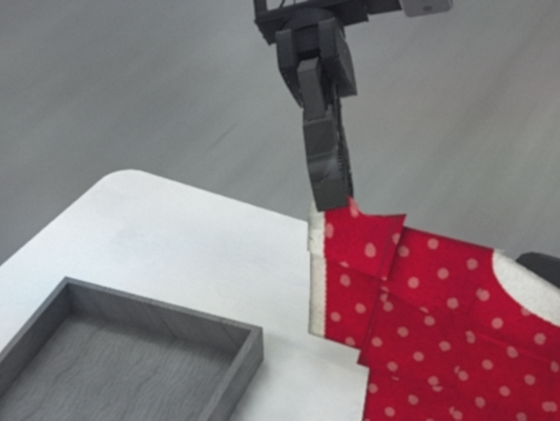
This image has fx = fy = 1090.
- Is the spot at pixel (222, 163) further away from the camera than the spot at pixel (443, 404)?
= yes
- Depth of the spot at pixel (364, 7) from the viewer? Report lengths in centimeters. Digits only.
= 97.1
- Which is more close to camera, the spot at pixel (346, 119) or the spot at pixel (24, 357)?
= spot at pixel (24, 357)
